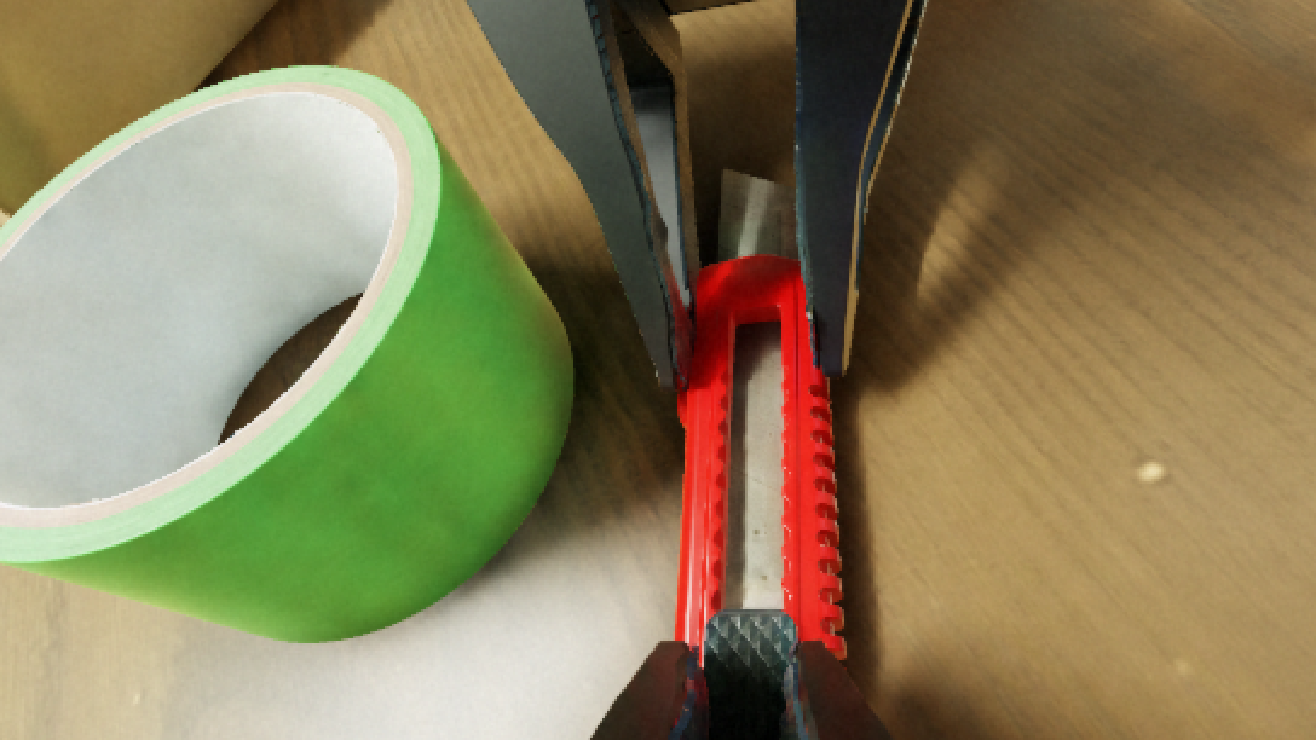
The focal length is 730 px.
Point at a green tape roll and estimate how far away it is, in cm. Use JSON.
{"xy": [56, 463], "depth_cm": 12.0}
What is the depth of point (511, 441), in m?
0.121
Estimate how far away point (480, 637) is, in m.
0.124
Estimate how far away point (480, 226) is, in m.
0.114
